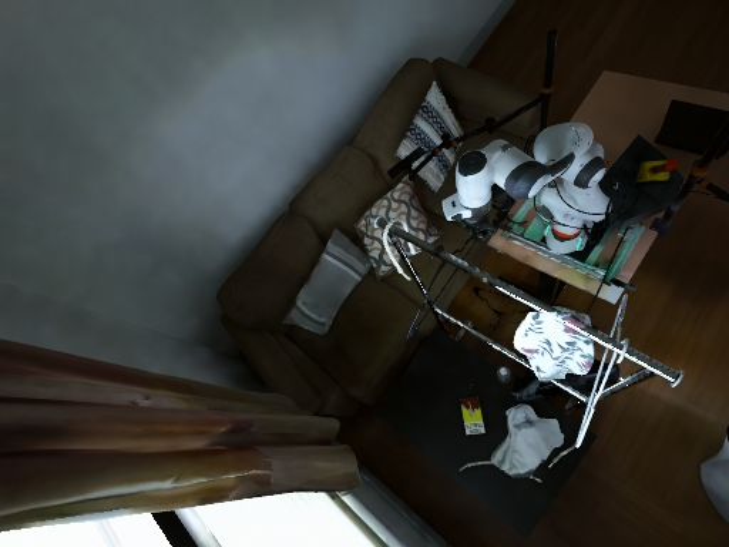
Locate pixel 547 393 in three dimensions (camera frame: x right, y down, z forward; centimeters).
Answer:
(84.6, 55.6, 178.4)

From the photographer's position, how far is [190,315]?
236.5 centimetres

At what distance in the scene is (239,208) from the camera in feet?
7.476

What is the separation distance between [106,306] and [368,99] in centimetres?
205.0

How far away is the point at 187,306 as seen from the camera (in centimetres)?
231.8

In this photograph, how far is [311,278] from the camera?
227.1cm

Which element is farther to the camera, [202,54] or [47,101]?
[202,54]

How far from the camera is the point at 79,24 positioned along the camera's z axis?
1369 mm

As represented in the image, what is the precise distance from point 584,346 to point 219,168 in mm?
1881

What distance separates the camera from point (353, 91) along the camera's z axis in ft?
8.351

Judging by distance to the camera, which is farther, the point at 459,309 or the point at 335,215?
the point at 459,309

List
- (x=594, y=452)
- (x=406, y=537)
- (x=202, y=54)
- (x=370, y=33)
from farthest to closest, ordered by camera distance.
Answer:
(x=370, y=33) → (x=594, y=452) → (x=406, y=537) → (x=202, y=54)

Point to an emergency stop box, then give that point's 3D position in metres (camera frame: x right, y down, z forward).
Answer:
(652, 168), at (1.213, -0.440, 1.623)

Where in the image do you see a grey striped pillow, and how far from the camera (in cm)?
[338, 258], 228.7 cm

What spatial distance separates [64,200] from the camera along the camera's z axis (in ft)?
5.194

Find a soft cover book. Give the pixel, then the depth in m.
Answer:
[476,418], 1.899 m

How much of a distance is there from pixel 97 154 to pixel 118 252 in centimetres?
47.5

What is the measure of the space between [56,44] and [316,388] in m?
1.816

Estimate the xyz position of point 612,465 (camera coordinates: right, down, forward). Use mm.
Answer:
(1308, 1008, 2032)

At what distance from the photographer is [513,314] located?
2.490 metres

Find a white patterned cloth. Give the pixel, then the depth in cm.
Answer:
(547, 351), 96.5 cm

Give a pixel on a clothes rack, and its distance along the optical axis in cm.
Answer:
(641,359), 77.8 cm
